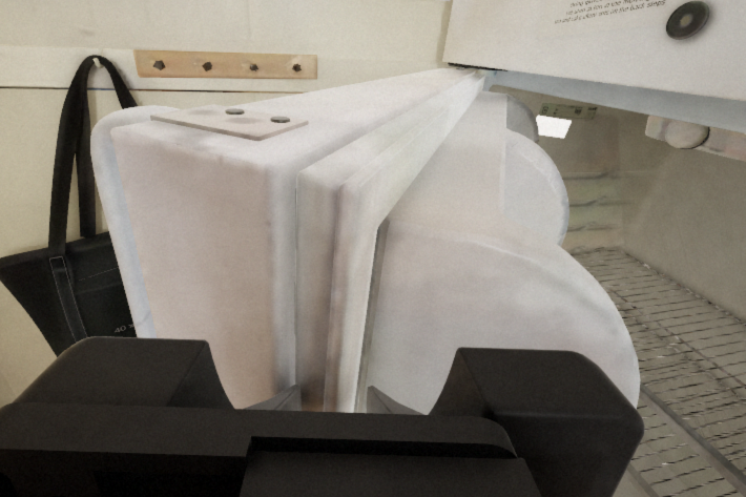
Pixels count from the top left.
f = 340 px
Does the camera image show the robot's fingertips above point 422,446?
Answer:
yes
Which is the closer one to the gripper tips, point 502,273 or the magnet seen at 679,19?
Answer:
point 502,273
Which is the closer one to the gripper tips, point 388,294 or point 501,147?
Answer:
point 388,294
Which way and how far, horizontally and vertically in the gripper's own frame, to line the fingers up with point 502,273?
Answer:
66 mm right and 57 mm up
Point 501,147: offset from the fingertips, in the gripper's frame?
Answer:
123 mm right, 77 mm up and 149 mm forward
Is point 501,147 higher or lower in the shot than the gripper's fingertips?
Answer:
higher
